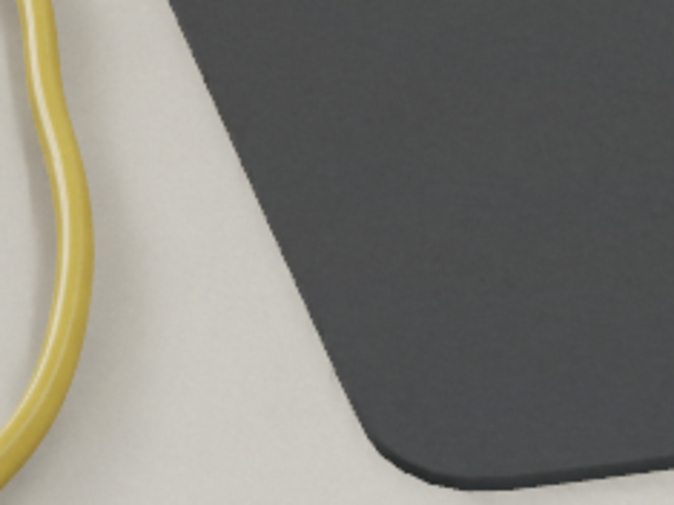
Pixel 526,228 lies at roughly 46.2 centimetres from the camera.
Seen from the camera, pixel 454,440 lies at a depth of 42.9 centimetres.
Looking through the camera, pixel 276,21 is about 49.7 centimetres away.
